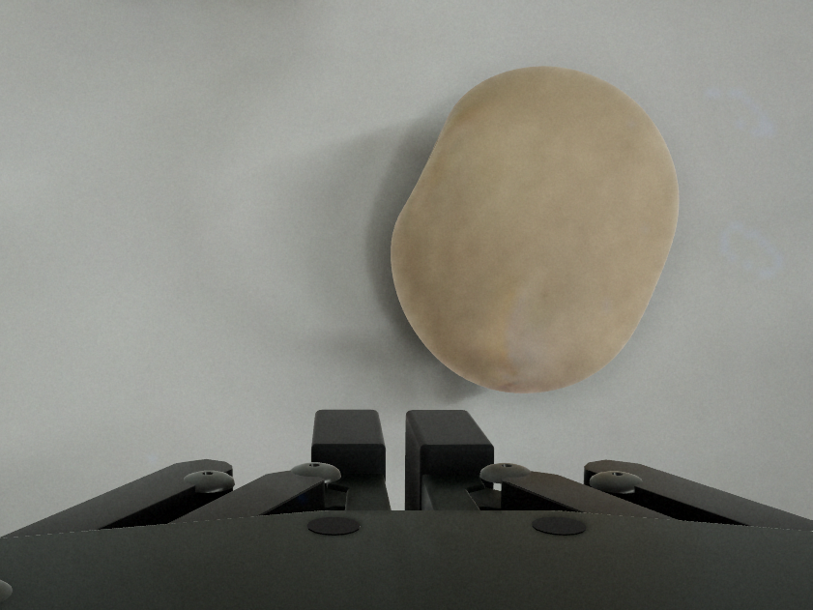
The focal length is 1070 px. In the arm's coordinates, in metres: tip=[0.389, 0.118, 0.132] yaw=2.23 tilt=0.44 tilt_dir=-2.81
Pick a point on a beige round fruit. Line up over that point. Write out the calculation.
Beige round fruit: at (589, 188)
Spot straight below the gripper: (297, 539)
Error right in the image ~ 0.042 m
Error up in the image ~ 0.055 m
Image right, in the arm's axes = (cos(yaw), sin(yaw)) = (cos(2.23), sin(2.23)) = (-0.612, 0.790)
Image up, in the arm's axes = (-sin(yaw), cos(yaw)) = (-0.790, -0.612)
Move = error right * image right + error up * image up = 0.042 * (-0.612, 0.790) + 0.055 * (-0.790, -0.612) = (-0.069, 0.000) m
Goal = tip + move = (0.389, 0.118) + (-0.069, 0.000) = (0.320, 0.118) m
Distance to move = sqrt((-0.069)**2 + 0.000**2) = 0.069 m
Lined up to begin with (within 0.02 m)? 0.069 >= 0.02, so no
